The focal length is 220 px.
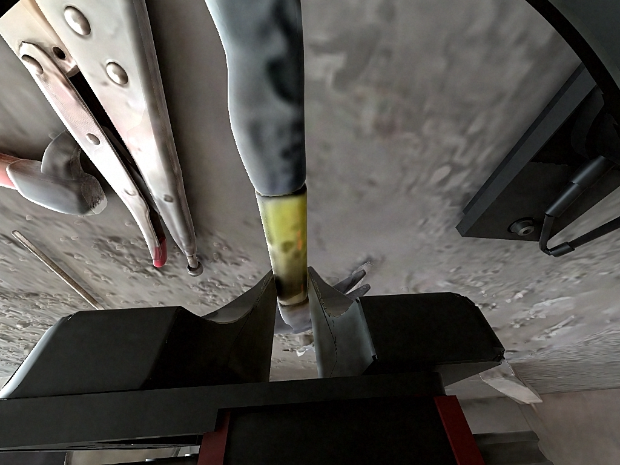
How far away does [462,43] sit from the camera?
10.2 cm

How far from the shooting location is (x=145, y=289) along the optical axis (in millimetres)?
260

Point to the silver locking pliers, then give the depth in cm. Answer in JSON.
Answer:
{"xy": [79, 55], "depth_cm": 9.2}

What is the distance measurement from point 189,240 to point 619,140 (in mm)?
254

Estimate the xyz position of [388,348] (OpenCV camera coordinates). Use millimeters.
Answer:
(11, 16, 30)

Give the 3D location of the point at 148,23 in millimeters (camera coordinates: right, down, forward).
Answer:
(-65, -85, 89)

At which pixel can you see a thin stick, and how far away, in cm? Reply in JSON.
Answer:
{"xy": [56, 270], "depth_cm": 21.5}

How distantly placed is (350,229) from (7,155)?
23.0cm

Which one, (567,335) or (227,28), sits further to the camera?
(567,335)

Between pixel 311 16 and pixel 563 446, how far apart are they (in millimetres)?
1413

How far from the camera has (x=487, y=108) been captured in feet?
0.400

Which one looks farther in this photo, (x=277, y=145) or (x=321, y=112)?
(x=321, y=112)

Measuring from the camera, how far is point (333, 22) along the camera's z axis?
0.097m

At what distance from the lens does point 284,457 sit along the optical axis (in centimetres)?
2.4

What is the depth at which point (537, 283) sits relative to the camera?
0.267 metres

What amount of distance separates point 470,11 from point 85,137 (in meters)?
0.194

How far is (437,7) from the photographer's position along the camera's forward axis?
9.3cm

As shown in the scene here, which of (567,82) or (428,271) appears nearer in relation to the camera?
(567,82)

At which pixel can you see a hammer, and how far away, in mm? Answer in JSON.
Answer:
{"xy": [68, 196], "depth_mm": 137}

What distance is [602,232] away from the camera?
0.140 m
